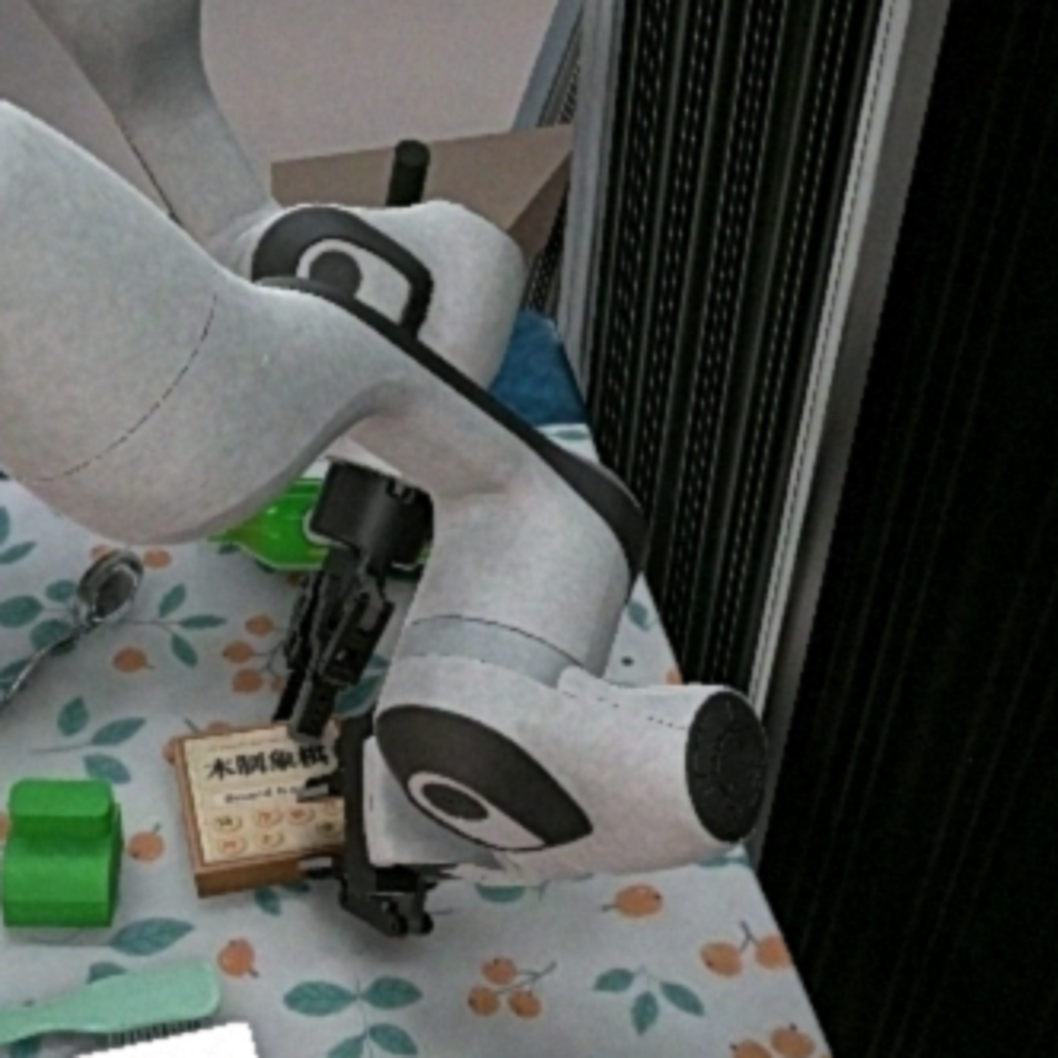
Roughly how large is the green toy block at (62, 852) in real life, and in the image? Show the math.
True size ≈ 8.4 cm
Endpoints: (62, 780), (62, 926)
Size in the image = 926 - 780 = 146 px
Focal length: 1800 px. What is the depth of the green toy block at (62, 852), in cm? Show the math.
Distance from the camera = focal length · true size / size in the image = 1800 · 8.4 / 146 = 103.6 cm
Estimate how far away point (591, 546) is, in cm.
82.6
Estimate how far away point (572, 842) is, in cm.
84.5
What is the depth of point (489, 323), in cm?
112.9
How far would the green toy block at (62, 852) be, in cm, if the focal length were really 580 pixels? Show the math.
Distance from the camera = focal length · true size / size in the image = 580 · 8.4 / 146 = 33.4 cm
